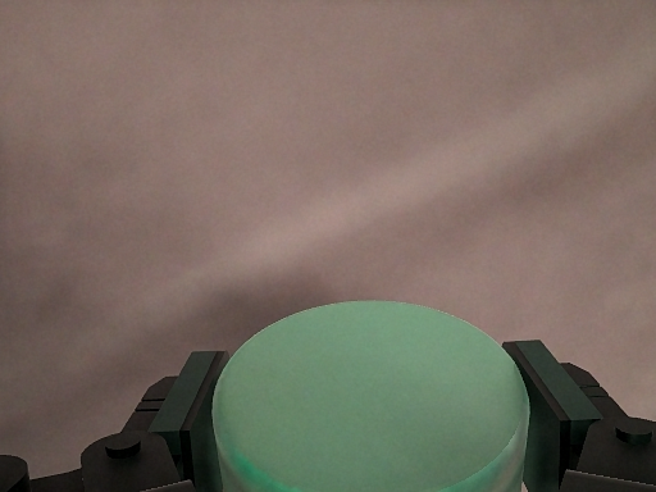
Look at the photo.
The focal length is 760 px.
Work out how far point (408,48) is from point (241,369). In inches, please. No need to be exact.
roughly 4 in

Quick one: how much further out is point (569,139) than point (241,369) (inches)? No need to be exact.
roughly 3 in

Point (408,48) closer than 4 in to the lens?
no

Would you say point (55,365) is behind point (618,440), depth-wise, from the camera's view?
yes

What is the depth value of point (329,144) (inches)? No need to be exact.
roughly 8 in

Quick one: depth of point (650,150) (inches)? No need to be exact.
roughly 9 in

